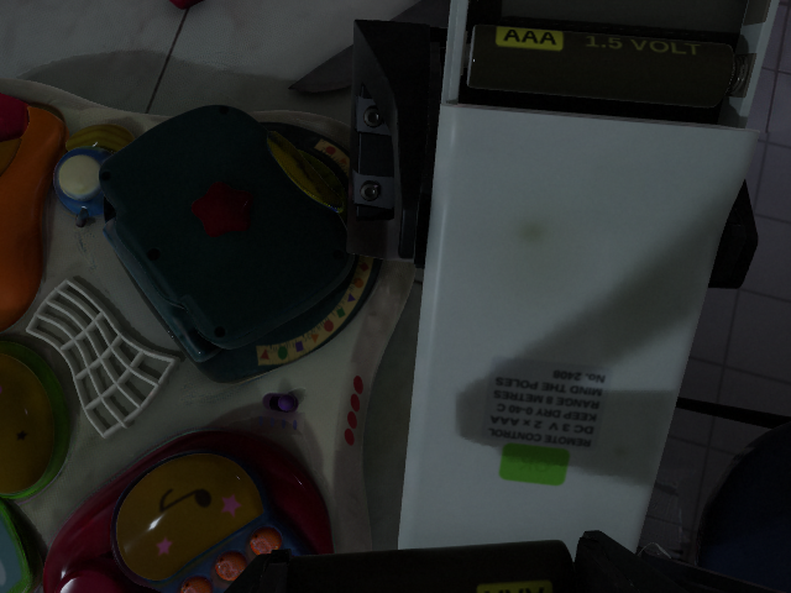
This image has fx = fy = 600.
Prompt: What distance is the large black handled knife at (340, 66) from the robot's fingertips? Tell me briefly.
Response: About 427 mm from the large black handled knife at (340, 66).

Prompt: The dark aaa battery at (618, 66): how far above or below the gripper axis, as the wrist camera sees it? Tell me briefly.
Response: Around 75 mm up, I think.

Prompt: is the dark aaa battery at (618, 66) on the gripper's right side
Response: yes

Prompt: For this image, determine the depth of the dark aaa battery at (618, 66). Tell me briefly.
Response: It's roughly 99 mm from the lens.

